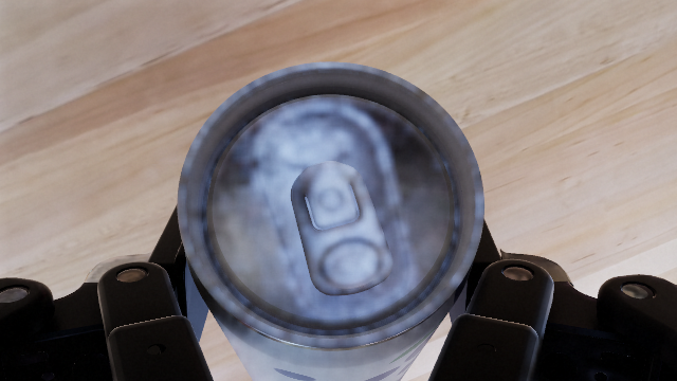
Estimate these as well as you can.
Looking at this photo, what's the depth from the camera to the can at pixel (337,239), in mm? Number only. 123
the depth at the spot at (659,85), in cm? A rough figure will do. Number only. 39
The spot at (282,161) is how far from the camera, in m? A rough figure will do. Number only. 0.13
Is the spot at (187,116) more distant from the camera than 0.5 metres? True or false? False.
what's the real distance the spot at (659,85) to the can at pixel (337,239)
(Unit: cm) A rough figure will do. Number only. 32
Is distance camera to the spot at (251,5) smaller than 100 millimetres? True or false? False.
